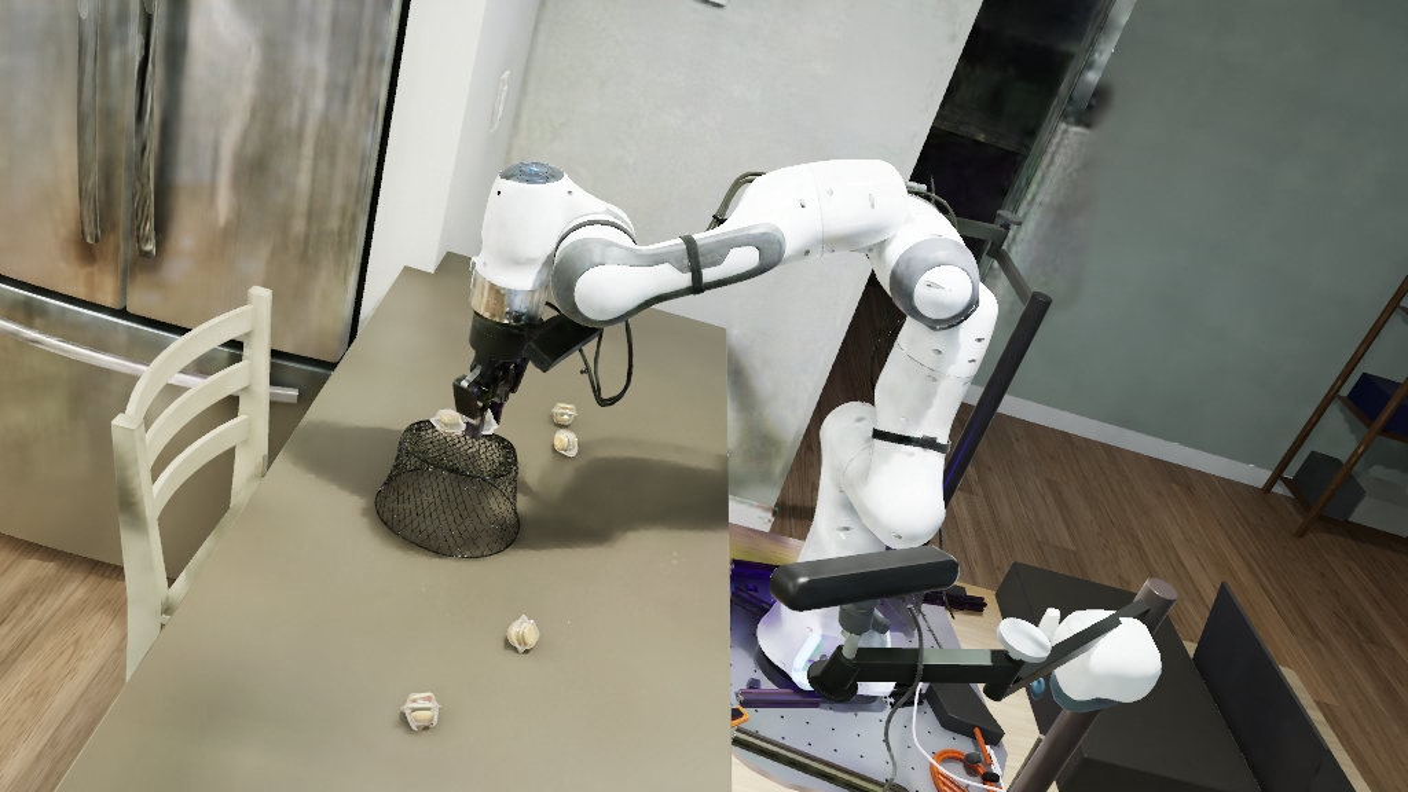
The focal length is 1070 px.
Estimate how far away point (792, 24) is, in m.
2.471
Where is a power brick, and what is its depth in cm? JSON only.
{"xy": [970, 714], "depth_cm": 163.6}
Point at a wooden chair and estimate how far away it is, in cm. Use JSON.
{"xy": [142, 609], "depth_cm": 153.3}
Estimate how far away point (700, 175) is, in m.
2.653
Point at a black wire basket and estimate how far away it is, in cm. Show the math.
Pixel: (481, 472)
Endpoints: (387, 477), (515, 504)
Size in pixels = √((515 - 387)² + (504 - 477)²) = 131 px
Physical size ≈ 18.0 cm
Distance = focal length × physical size / size in pixels = 1070 × 18.0 / 131 = 147.0 cm
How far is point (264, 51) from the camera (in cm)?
178.9
